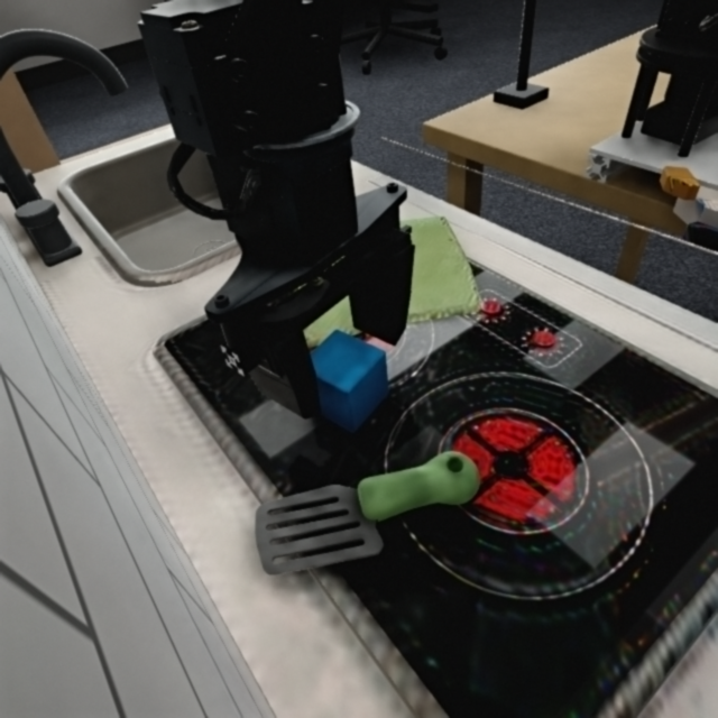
Quick one: depth of the spatula seen at (448,479)?
A. 3 inches
B. 8 inches
C. 13 inches
D. 5 inches
Answer: B
Tell me how much more distant the spot at (702,52) is than the blue cube seen at (347,362).
A. 3 inches
B. 5 inches
Answer: B
which one is more distant the spot at (291,211) or the spot at (110,173)
A. the spot at (110,173)
B. the spot at (291,211)
Answer: A
How far is the spot at (477,479) from the blue cube seen at (347,362)?
A. 3 inches
B. 5 inches
Answer: A
how far the spatula seen at (448,479) from the spot at (291,211)
A. 2 inches
B. 4 inches
C. 7 inches
D. 3 inches
Answer: B
